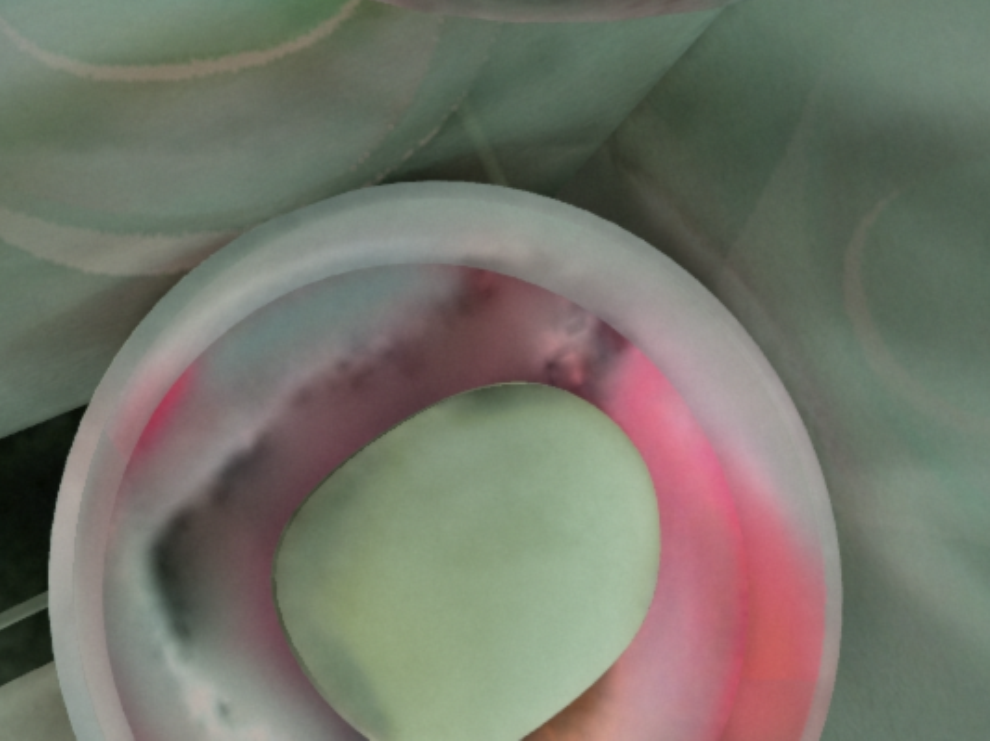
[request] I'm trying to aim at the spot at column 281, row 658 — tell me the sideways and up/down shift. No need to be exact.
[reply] I'd say 4cm left and 6cm down.
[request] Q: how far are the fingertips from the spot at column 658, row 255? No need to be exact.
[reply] I'd put it at 13cm.
